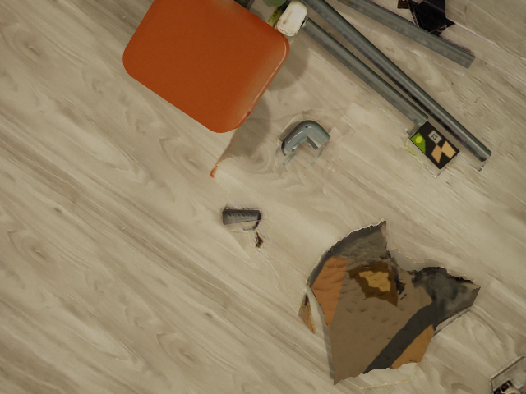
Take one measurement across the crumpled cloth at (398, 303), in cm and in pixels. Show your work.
True size ≈ 31.8 cm
Edges: (378, 224), (414, 362)
Size in pixels = √((414 − 378)² + (362 − 224)²) = 143 px
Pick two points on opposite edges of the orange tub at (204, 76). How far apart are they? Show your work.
True size ≈ 22.8 cm
Edges: (146, 13), (263, 93)
Size in pixels = √((263 − 146)² + (93 − 13)²) = 142 px
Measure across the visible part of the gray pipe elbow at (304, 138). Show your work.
True size ≈ 9.5 cm
Edges: (285, 155), (320, 125)
Size in pixels = √((320 − 285)² + (155 − 125)²) = 46 px
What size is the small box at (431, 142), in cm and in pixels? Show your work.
True size ≈ 9.6 cm
Edges: (417, 128), (449, 160)
Size in pixels = √((449 − 417)² + (160 − 128)²) = 45 px
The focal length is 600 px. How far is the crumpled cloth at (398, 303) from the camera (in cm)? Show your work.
Depth = focal length × true size ÷ size in pixels = 600 × 31.8 ÷ 143 = 133.4 cm
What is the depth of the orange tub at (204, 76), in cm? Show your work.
Depth = focal length × true size ÷ size in pixels = 600 × 22.8 ÷ 142 = 96.3 cm
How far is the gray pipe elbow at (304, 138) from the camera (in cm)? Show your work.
Depth = focal length × true size ÷ size in pixels = 600 × 9.5 ÷ 46 = 123.9 cm
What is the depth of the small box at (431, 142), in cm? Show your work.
Depth = focal length × true size ÷ size in pixels = 600 × 9.6 ÷ 45 = 128.0 cm
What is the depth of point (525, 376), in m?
1.319
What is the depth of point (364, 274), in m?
1.258
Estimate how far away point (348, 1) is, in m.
1.172
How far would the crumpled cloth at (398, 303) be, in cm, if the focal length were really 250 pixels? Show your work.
Depth = focal length × true size ÷ size in pixels = 250 × 31.8 ÷ 143 = 55.6 cm
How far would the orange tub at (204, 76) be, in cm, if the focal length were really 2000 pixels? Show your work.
Depth = focal length × true size ÷ size in pixels = 2000 × 22.8 ÷ 142 = 321.1 cm
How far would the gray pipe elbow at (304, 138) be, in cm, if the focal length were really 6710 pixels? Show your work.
Depth = focal length × true size ÷ size in pixels = 6710 × 9.5 ÷ 46 = 1385.8 cm
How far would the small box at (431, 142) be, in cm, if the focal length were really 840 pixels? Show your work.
Depth = focal length × true size ÷ size in pixels = 840 × 9.6 ÷ 45 = 179.2 cm
